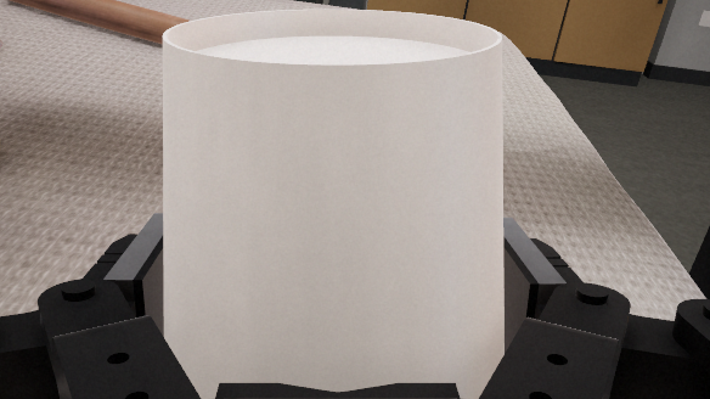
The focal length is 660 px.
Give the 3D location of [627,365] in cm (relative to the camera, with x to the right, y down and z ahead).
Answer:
(4.3, 2.6, 10.3)

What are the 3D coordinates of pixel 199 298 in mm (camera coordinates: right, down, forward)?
(-23, 15, 98)

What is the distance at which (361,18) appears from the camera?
12.8 cm

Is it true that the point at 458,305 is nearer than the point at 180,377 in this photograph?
No

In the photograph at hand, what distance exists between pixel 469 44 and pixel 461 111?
0.031m

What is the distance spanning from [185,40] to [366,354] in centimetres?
5.9

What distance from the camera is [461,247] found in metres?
0.096

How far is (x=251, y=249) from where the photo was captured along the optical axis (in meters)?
0.091

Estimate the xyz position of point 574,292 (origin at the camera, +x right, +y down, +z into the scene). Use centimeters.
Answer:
(3.6, 1.5, 10.9)

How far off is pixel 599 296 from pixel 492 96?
0.037 meters

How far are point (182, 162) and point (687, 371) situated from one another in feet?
0.269

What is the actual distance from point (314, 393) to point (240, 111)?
0.037 m

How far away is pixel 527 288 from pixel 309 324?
4.4 cm

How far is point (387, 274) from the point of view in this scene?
0.297 feet

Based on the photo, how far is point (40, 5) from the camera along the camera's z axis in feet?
2.109

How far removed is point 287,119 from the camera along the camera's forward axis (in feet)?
0.273

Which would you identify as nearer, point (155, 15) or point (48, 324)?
point (48, 324)

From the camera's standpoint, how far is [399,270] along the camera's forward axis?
9.1 cm

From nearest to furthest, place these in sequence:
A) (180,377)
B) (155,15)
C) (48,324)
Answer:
1. (180,377)
2. (48,324)
3. (155,15)

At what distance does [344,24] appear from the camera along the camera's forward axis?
128 millimetres

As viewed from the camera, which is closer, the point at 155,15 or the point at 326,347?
the point at 326,347

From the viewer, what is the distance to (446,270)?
95mm

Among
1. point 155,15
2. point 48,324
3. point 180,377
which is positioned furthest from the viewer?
point 155,15
